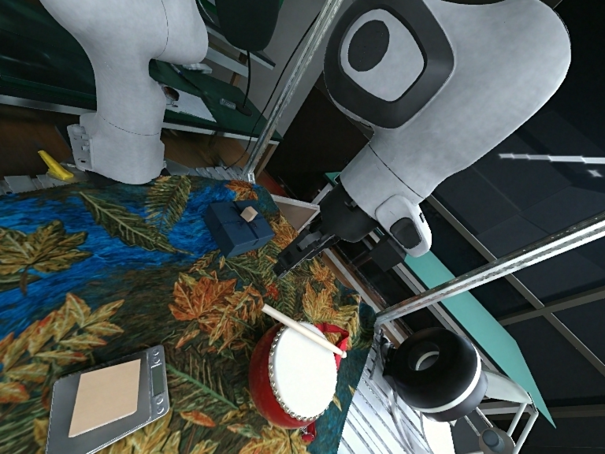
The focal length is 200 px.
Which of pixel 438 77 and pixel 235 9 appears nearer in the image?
pixel 438 77

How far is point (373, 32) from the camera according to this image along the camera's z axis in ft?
0.499

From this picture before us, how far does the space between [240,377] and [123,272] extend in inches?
12.79

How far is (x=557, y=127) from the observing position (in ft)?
4.066

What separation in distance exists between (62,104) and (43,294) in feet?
2.133

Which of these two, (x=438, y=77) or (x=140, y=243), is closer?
(x=438, y=77)

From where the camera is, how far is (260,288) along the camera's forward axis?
56.3cm

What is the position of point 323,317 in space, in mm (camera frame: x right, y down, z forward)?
(67, 288, 632)

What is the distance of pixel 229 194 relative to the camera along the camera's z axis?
2.359 feet

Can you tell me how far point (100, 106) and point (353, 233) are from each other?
21.46 inches

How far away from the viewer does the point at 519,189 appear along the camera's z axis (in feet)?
4.601

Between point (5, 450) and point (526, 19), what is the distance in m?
0.646

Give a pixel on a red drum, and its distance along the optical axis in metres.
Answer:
(280, 378), 0.349 metres

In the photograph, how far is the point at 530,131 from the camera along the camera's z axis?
129.9 centimetres

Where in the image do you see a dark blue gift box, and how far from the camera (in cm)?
[207, 221], 57.6 cm

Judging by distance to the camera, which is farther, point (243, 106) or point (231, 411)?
point (243, 106)

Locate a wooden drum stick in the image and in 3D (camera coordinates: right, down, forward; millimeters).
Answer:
(275, 314), at (-55, 178, 401)

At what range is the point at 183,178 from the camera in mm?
598

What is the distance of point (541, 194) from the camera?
1355 mm

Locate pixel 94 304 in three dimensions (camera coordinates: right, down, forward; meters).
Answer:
(-0.370, 0.138, 0.353)

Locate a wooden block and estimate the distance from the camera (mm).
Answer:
[102, 407], 247 mm
